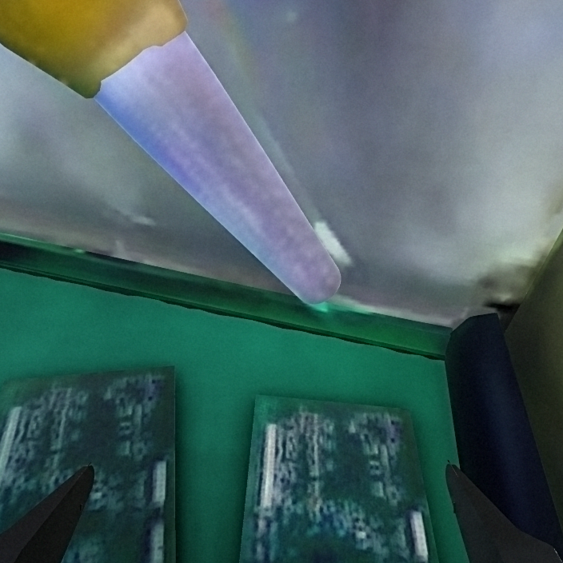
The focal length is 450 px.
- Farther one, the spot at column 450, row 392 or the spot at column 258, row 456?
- the spot at column 450, row 392
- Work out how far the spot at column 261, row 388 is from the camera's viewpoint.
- 12.1 inches
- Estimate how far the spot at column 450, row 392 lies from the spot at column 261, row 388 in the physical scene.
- 5.2 inches
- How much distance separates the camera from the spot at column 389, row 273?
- 13.3 inches
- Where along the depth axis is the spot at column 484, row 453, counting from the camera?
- 10.7 inches
